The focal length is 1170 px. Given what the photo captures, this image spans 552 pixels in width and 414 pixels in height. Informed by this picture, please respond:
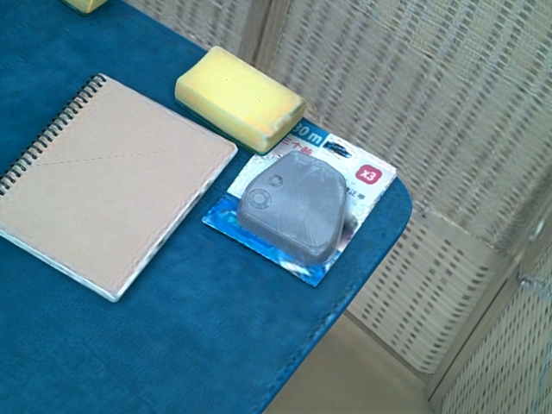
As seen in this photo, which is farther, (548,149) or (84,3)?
(548,149)

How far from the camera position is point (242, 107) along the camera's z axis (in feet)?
3.748

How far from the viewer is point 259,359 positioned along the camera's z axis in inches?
40.14

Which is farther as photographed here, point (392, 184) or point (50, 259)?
point (392, 184)

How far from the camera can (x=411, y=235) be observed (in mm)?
1697

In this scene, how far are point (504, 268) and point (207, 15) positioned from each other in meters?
0.580

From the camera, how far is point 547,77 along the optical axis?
1385mm

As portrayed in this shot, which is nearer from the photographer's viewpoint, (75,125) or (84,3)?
(75,125)

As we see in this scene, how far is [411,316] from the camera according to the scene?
5.893 ft

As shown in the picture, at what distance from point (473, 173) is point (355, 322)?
457 mm

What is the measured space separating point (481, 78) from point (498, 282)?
1.058 ft

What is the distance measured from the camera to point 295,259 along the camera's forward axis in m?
1.082

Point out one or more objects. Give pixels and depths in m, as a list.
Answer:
- yellow sponge (262, 121): 1.136 m
- spiral notebook (153, 157): 1.117 m

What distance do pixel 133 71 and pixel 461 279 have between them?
2.224 ft

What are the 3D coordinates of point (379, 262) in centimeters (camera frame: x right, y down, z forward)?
(9.8, 5.3, 111.1)

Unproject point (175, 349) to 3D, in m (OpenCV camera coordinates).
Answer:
(-0.086, 0.123, 1.010)

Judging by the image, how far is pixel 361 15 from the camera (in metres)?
1.533

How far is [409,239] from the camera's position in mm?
1706
